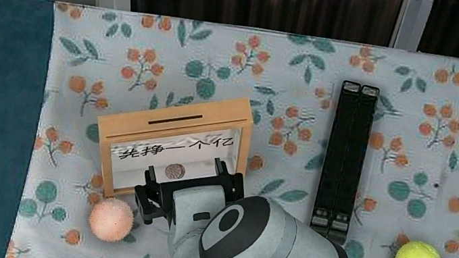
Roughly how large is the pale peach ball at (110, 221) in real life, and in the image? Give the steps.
True size: about 6.6 cm
Edges: (104, 240), (118, 198)
Size in pixels = sqrt((118 - 104)^2 + (240 - 198)^2) = 44 px
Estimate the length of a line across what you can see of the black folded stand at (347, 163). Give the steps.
True size: about 6.1 cm
Edges: (324, 158), (362, 167)
Size in pixels = sqrt((362 - 324)^2 + (167 - 158)^2) = 39 px
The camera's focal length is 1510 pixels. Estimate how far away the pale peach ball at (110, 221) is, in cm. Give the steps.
Distance = focal length * true size / size in pixels = 1510 * 6.6 / 44 = 226.5 cm
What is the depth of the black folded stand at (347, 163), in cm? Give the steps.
Distance = focal length * true size / size in pixels = 1510 * 6.1 / 39 = 236.2 cm
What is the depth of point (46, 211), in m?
2.319
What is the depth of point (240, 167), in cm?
229.9
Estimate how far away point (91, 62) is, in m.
2.409
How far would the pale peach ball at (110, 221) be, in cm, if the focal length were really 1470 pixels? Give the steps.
Distance = focal length * true size / size in pixels = 1470 * 6.6 / 44 = 220.5 cm
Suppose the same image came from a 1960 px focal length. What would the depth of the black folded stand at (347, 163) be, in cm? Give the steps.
Distance = focal length * true size / size in pixels = 1960 * 6.1 / 39 = 306.6 cm
